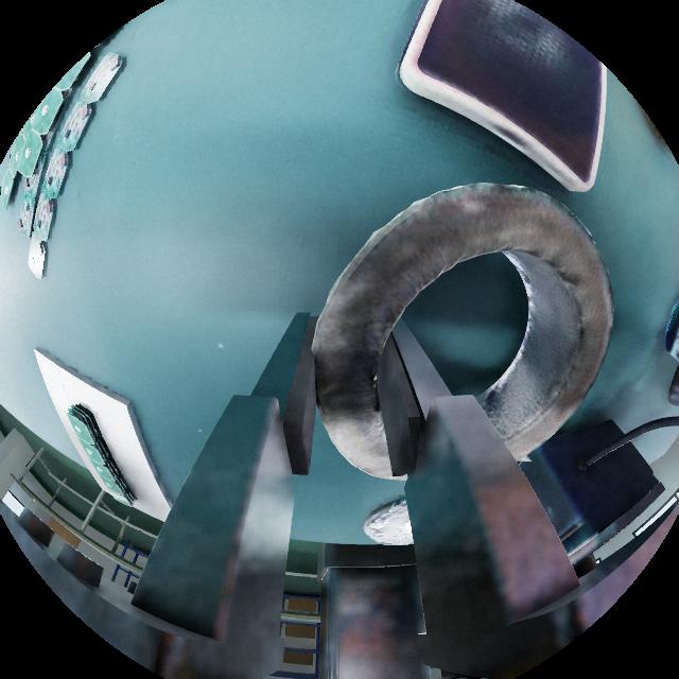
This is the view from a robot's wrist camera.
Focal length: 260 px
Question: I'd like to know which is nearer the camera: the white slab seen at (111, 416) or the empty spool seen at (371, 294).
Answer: The nearer one is the empty spool.

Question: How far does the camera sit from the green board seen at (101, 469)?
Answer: I'd say 5.8 in.

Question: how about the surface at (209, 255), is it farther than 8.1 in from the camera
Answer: no

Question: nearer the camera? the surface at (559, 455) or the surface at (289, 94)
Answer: The surface at (289, 94) sits closer.

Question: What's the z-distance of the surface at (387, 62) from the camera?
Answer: Its depth is about 2.2 in.

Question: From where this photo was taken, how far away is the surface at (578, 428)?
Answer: The depth is 5.7 in.

